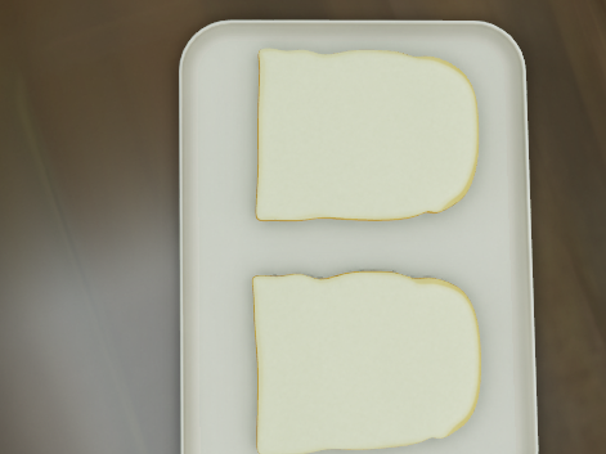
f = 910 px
- the white bread slice at pixel (x=426, y=142) camera depth: 0.575 m
- depth to the surface at (x=155, y=89): 0.583 m
- lens-to-surface at (x=321, y=396) distance: 0.562 m
